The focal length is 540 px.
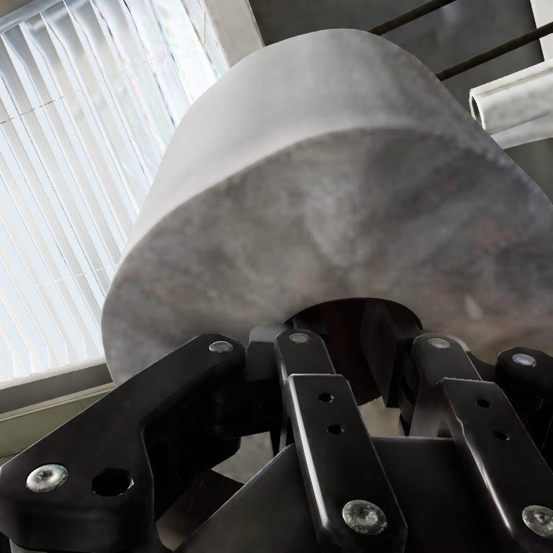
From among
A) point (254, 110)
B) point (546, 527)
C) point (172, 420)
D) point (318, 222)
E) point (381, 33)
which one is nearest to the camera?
point (546, 527)

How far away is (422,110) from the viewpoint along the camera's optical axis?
131mm

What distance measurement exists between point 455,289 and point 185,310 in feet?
0.235

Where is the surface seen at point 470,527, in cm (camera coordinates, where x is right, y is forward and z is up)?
(2.9, 8.0, -3.7)

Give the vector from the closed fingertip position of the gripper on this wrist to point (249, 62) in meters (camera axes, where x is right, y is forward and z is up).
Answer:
(-0.029, 0.031, 0.092)

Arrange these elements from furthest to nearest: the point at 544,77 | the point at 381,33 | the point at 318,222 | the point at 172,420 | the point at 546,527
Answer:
the point at 544,77, the point at 381,33, the point at 318,222, the point at 172,420, the point at 546,527

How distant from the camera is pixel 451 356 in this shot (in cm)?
12.3

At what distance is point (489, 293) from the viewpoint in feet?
0.465

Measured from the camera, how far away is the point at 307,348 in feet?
0.403

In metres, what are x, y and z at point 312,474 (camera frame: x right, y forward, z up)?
(0.005, 0.080, -0.029)

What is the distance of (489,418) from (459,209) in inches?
2.06

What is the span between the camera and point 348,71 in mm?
155

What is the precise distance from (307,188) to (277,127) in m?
0.019

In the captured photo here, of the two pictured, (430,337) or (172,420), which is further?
(430,337)

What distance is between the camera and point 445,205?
0.127 meters

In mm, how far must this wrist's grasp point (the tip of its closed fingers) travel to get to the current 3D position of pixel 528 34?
238

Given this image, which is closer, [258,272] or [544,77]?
[258,272]

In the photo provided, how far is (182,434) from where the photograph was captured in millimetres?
120

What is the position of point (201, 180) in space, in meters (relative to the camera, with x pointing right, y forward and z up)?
(-0.018, 0.131, 0.023)

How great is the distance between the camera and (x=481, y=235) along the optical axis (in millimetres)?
132

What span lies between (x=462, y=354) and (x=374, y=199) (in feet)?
0.134

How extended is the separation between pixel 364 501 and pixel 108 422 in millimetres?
45

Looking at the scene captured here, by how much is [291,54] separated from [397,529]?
160 millimetres

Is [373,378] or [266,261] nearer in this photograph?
[266,261]

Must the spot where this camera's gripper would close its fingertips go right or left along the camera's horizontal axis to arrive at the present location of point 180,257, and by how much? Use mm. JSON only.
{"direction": "left", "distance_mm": 43}

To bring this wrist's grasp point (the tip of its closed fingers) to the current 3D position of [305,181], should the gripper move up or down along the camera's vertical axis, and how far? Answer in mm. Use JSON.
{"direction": "up", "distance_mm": 33}

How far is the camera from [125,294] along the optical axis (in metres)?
0.141
